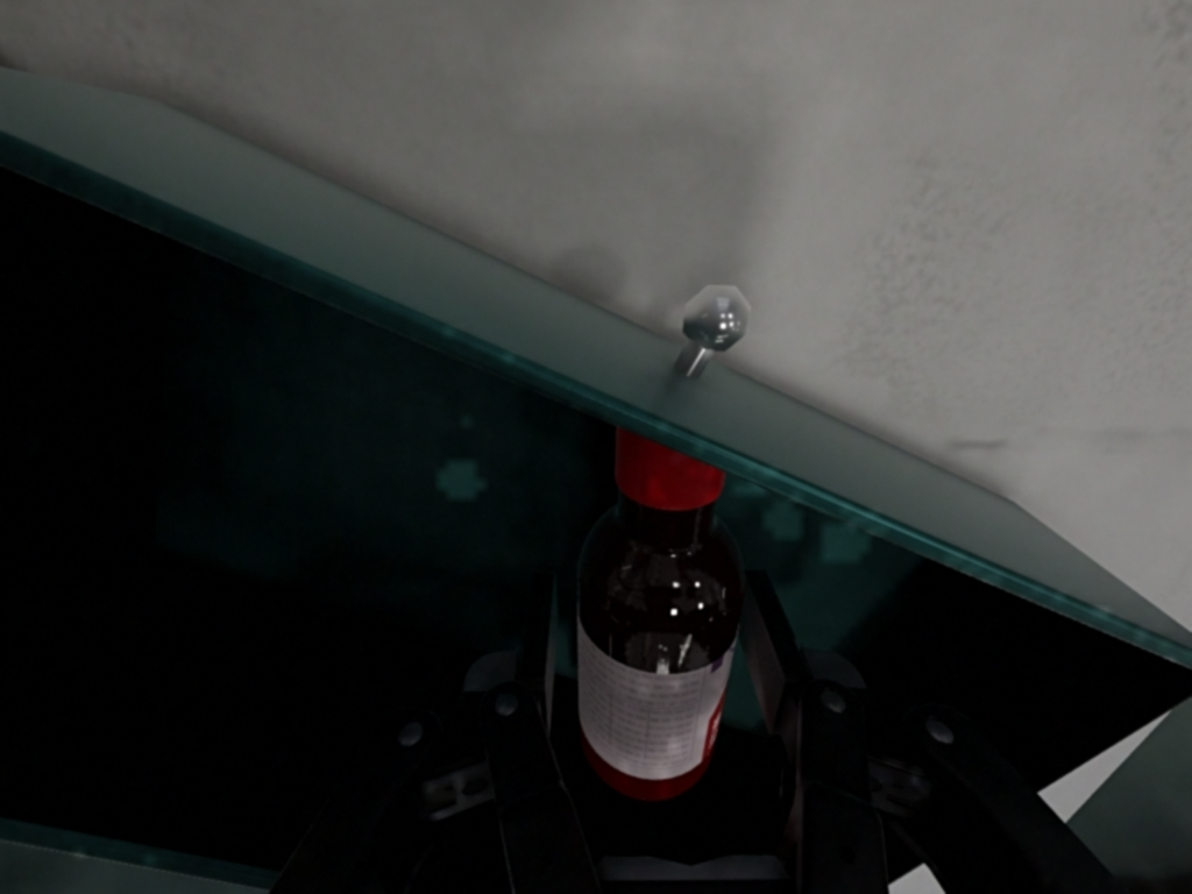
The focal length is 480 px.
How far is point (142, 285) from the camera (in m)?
0.108
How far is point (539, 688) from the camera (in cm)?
10.9
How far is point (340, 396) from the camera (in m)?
0.128
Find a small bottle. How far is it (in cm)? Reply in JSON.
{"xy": [653, 647], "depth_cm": 11.0}
